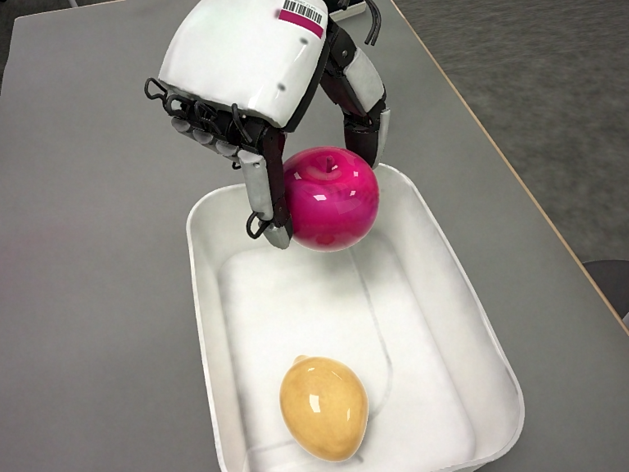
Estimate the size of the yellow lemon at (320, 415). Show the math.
Real size: about 7.0 cm
Edge pixels: (308, 452), (338, 360)
Size in the image = sqrt((338 - 308)^2 + (452 - 360)^2) = 97 px
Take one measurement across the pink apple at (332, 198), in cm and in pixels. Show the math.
Real size: about 7.7 cm
Edge pixels: (323, 145), (341, 249)
Size in the image = sqrt((341 - 323)^2 + (249 - 145)^2) = 106 px
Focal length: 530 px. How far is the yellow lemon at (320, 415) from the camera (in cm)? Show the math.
Depth = focal length * real size / size in the image = 530 * 7.0 / 97 = 38.2 cm
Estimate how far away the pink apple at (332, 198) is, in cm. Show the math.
Depth = focal length * real size / size in the image = 530 * 7.7 / 106 = 38.5 cm
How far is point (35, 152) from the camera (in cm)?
66.4
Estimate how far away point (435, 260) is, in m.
0.459
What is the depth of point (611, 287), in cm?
118.0
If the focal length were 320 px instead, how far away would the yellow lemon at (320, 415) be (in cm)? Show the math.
Depth = focal length * real size / size in the image = 320 * 7.0 / 97 = 23.1 cm
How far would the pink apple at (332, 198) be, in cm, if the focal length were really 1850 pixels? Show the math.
Depth = focal length * real size / size in the image = 1850 * 7.7 / 106 = 134.4 cm
